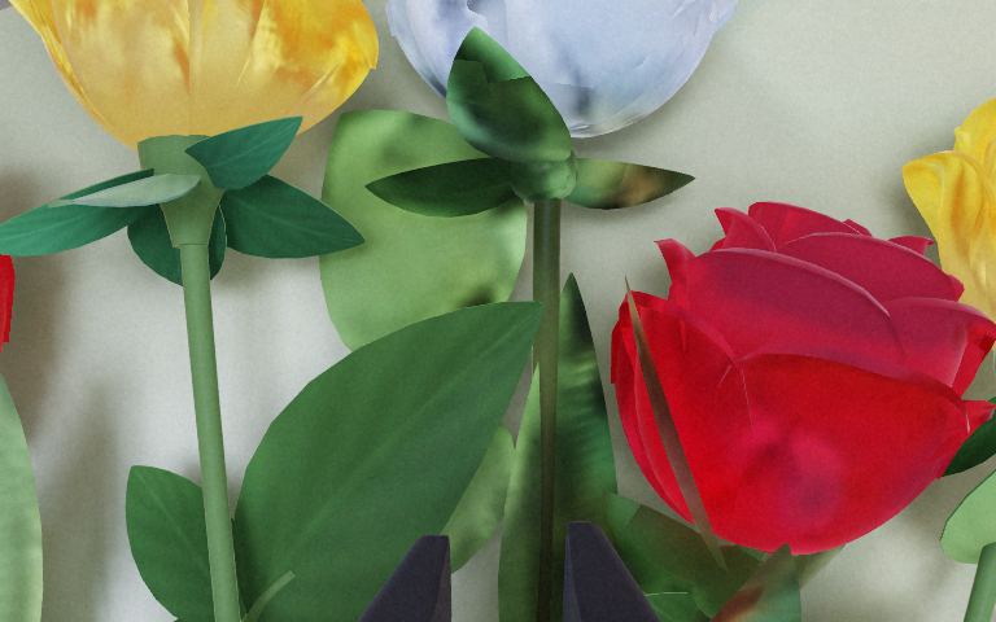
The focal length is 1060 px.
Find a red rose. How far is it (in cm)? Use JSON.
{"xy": [799, 342], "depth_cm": 13.5}
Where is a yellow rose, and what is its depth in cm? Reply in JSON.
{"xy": [186, 74], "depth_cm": 13.6}
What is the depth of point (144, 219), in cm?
15.0
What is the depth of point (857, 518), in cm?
14.5
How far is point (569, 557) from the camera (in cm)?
9.9
